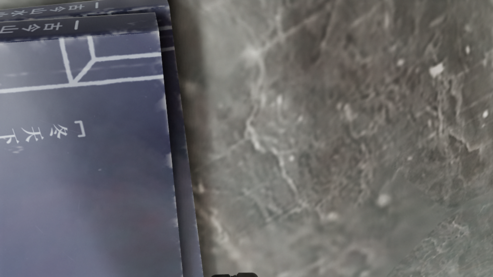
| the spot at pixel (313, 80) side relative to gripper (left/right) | Right. |
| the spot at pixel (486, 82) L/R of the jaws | Right. |
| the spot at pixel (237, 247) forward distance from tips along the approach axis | 0.04 meters. |
